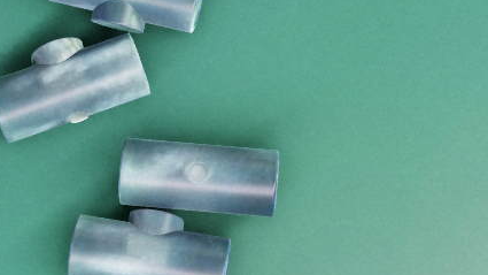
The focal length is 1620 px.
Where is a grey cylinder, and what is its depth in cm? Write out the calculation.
Location: (108, 68)
Edge pixels: (52, 40), (79, 121)
Apparent span = sqrt((79 - 52)^2 + (121 - 40)^2) = 85 px
Real span: about 6.2 cm
Depth = focal length * real span / apparent span = 1620 * 6.2 / 85 = 118.2 cm
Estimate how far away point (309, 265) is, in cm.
116.4
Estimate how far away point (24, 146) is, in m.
1.20
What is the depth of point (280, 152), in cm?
118.3
